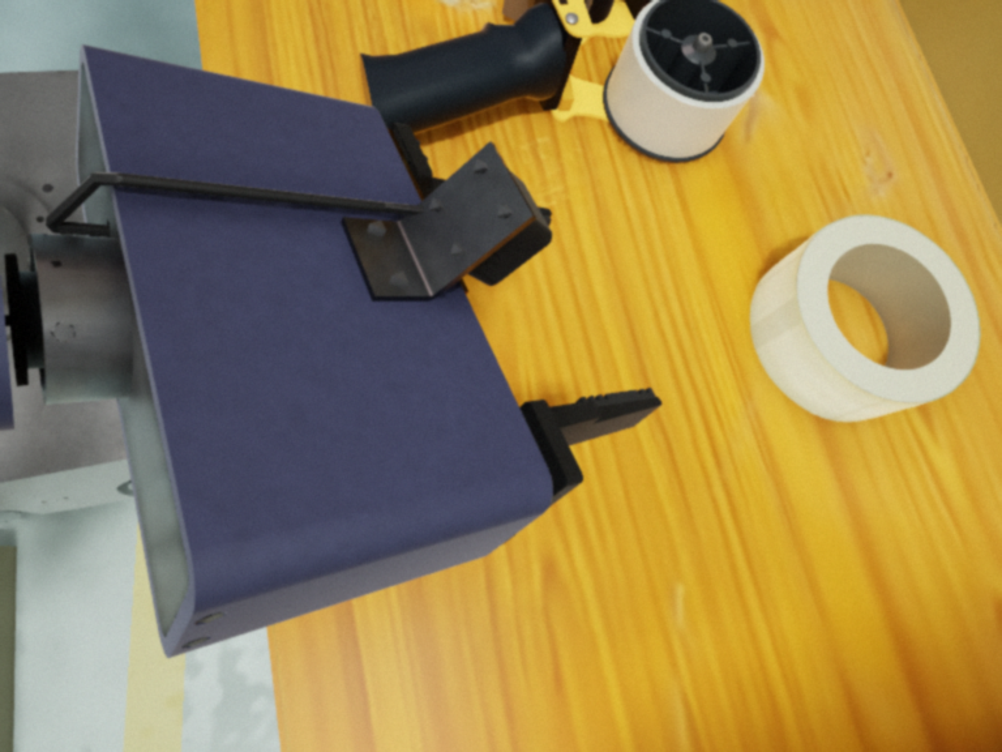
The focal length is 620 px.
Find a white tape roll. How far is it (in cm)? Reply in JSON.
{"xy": [943, 341], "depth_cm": 35.3}
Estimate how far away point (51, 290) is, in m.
0.12
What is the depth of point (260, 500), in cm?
11.5
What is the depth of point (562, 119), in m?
0.41
